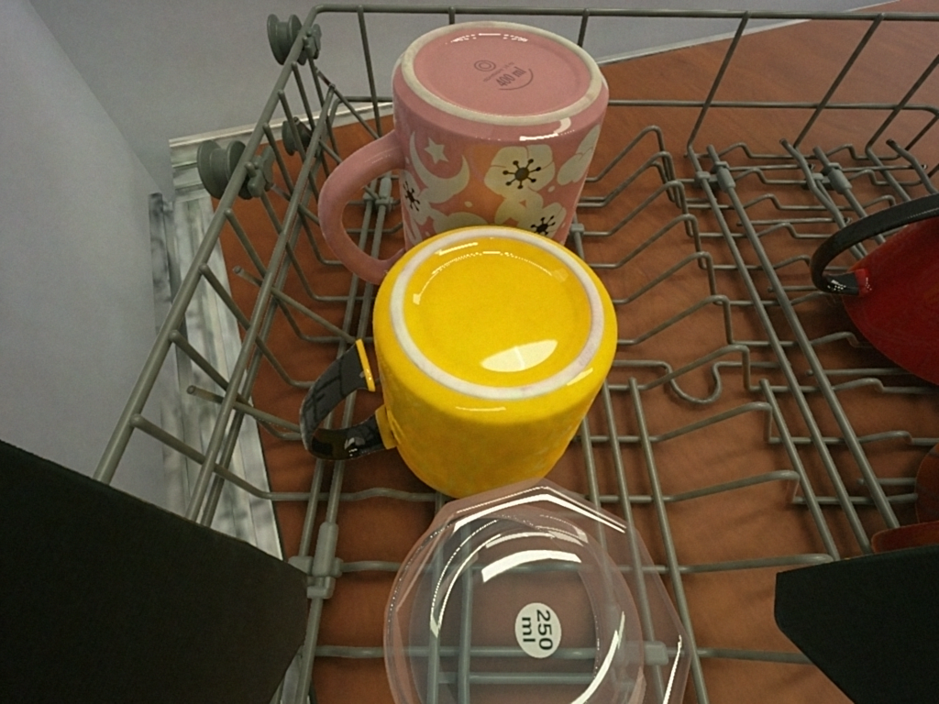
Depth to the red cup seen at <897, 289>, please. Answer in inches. About 8 in.
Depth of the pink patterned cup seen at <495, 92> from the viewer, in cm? About 16 cm.
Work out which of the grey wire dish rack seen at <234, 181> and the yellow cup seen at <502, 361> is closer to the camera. The yellow cup.
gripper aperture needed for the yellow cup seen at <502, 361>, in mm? About 81 mm.
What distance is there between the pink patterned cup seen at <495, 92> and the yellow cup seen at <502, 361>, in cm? About 10 cm.
